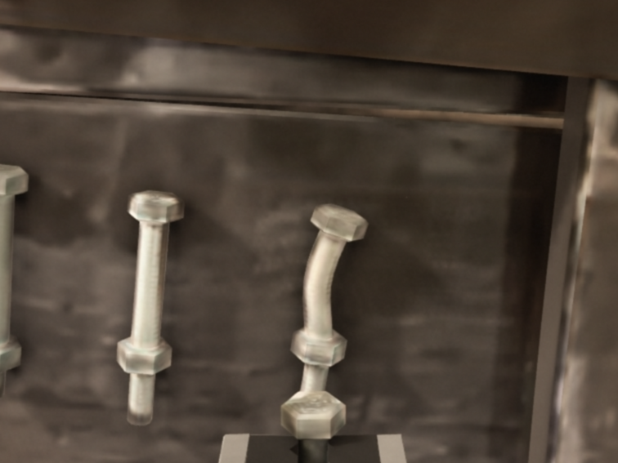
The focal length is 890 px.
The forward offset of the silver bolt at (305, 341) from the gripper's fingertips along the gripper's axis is 0.047m.
